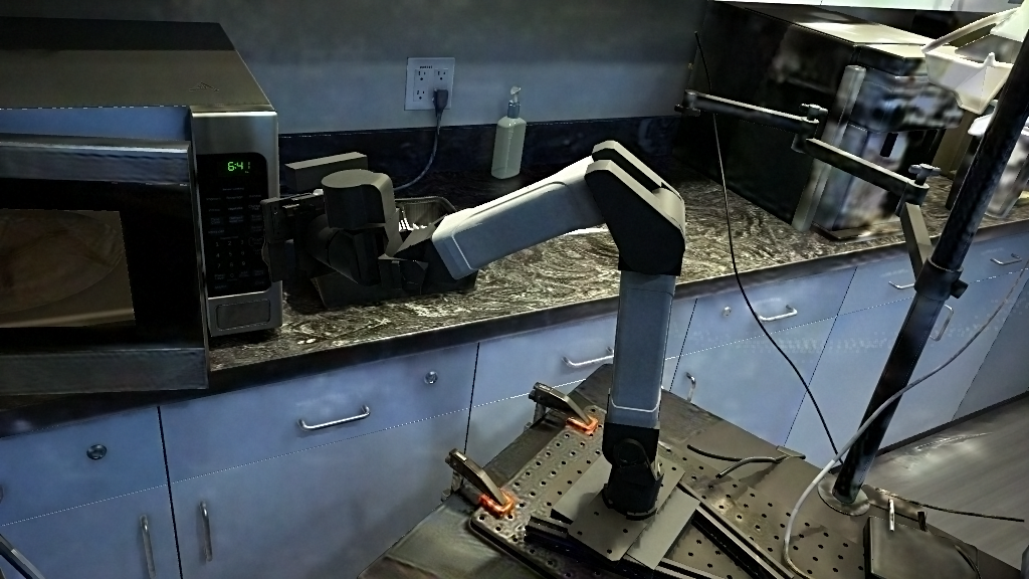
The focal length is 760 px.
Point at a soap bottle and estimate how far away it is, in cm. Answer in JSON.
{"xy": [510, 135], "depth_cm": 170.8}
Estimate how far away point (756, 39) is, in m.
1.752
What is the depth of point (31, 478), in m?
0.996
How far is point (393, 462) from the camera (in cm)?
131.7
